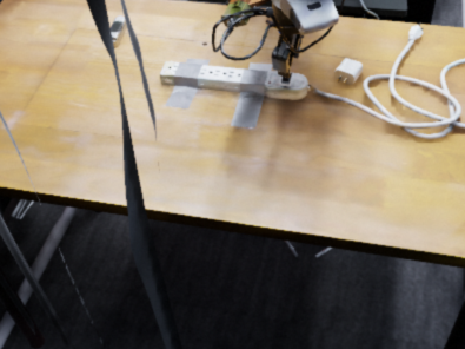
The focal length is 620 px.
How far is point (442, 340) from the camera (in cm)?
164.5
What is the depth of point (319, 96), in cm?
118.9
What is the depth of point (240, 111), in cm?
116.7
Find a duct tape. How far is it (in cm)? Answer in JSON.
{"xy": [250, 116], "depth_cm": 115.7}
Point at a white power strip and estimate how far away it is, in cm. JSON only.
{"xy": [273, 80], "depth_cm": 118.0}
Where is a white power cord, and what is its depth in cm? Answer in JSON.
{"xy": [413, 32], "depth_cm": 127.7}
